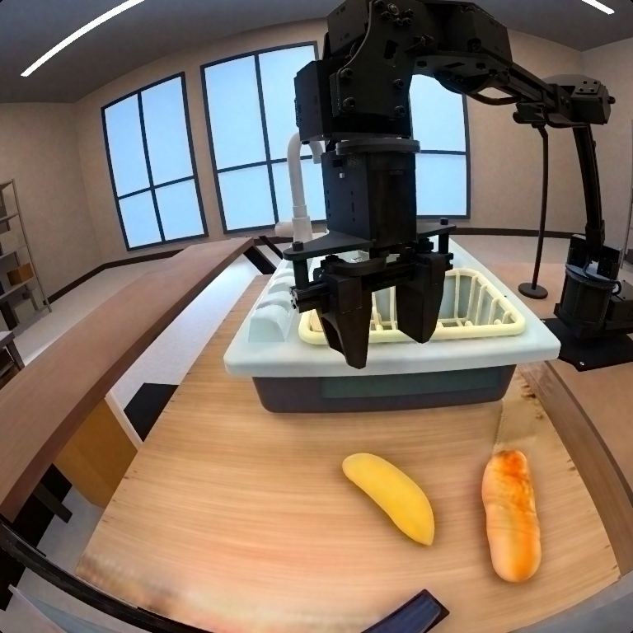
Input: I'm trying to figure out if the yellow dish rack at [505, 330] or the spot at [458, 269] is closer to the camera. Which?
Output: The yellow dish rack at [505, 330].
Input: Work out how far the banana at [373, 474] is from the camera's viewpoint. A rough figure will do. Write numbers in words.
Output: Seven inches.
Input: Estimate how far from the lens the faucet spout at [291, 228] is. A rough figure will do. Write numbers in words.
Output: Eighteen inches.
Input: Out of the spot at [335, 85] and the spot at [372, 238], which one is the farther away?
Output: The spot at [372, 238].
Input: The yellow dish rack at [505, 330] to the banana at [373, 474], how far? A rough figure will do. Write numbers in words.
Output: Six inches.
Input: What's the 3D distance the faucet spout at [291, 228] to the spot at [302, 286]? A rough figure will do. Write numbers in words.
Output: Thirteen inches.
